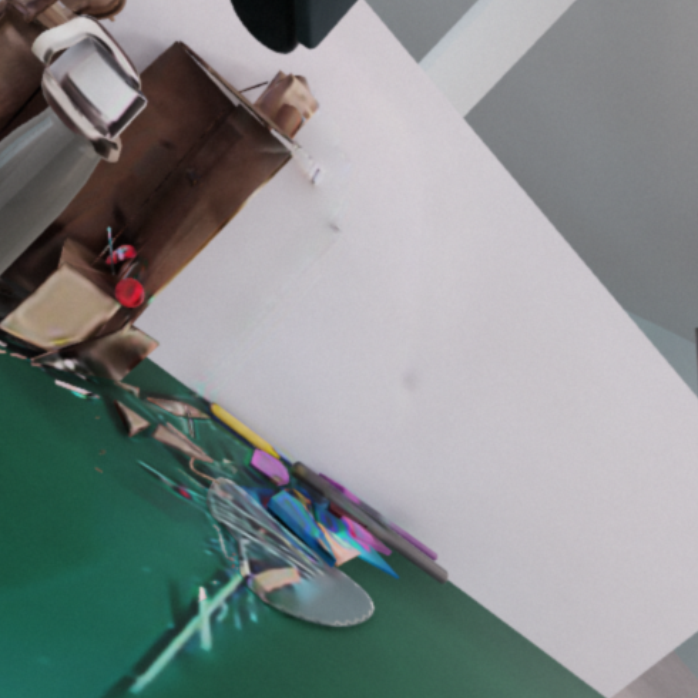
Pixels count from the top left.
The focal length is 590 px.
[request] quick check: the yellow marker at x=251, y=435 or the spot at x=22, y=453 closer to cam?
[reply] the spot at x=22, y=453
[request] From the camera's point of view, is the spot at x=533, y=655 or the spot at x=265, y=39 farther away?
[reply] the spot at x=533, y=655
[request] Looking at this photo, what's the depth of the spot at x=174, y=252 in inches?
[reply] 21.5 inches
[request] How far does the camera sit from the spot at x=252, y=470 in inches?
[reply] 26.5 inches
